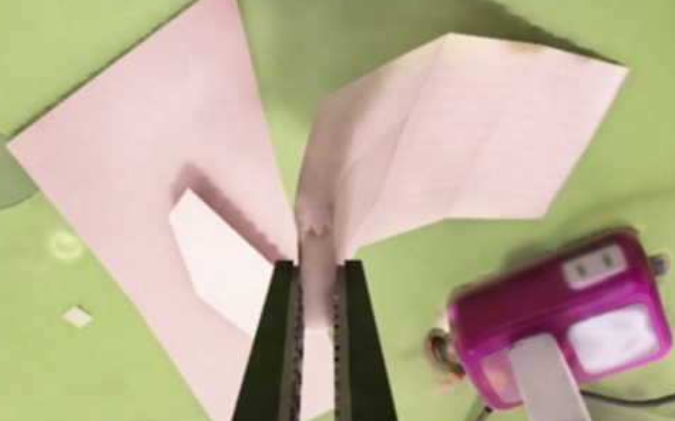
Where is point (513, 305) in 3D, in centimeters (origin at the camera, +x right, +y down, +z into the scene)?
(8.6, 4.6, 34.5)

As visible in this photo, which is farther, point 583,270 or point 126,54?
point 583,270

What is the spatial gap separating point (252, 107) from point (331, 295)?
137 mm

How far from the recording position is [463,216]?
0.326 m

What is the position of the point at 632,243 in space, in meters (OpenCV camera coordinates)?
(0.141, 0.016, 0.338)

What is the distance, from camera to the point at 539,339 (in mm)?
337

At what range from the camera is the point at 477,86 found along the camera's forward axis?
0.272m

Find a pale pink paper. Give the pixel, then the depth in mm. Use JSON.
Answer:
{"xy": [464, 113], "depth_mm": 279}

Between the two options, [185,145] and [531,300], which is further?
[531,300]

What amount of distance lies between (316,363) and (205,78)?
17.9 cm

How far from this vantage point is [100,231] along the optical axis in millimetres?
337

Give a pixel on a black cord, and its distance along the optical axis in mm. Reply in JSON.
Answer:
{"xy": [611, 401], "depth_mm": 371}

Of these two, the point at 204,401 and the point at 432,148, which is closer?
the point at 432,148

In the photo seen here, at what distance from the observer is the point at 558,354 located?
1.078 ft

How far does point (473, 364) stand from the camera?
0.352 meters

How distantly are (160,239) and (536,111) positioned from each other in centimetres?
18.6

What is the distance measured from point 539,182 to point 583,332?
0.253ft

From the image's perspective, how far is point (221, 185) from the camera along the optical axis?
32.4cm

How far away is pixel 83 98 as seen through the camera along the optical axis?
29.3 centimetres

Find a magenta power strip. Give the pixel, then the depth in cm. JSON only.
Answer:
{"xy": [594, 315], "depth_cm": 33.4}
